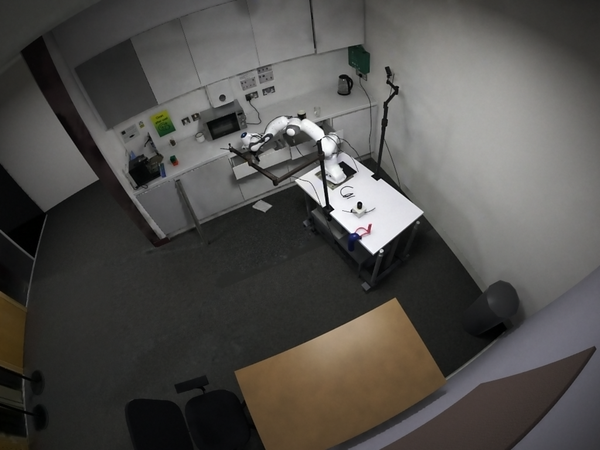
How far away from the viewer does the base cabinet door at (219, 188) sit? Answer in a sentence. Along the camera's viewing axis, the base cabinet door at (219, 188) is 3.03 m out.
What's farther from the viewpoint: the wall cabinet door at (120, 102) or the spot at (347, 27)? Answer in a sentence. Between the wall cabinet door at (120, 102) and the spot at (347, 27), the one lying at greater depth is the spot at (347, 27).
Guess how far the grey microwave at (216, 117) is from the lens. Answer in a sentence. The camera is separated from the grey microwave at (216, 117) by 2.67 m.
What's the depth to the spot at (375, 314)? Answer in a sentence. The distance between the lens and the spot at (375, 314) is 1.79 m.
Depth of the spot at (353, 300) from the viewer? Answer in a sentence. Relative to the camera, the spot at (353, 300) sits at a depth of 2.61 m.
